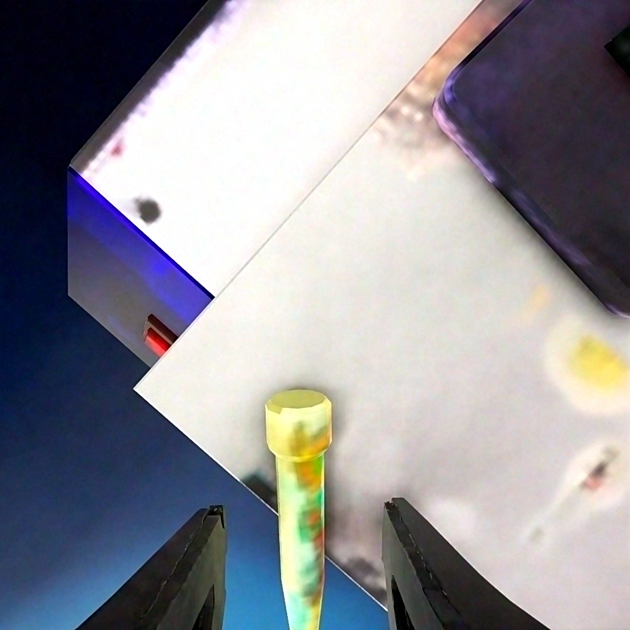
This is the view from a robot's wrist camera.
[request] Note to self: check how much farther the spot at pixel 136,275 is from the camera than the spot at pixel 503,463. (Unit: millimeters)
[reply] Approx. 54mm.
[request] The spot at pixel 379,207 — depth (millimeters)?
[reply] Approx. 90mm.
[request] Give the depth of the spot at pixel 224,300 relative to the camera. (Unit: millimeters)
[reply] Approx. 91mm.
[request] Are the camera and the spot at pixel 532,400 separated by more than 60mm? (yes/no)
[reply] Yes.
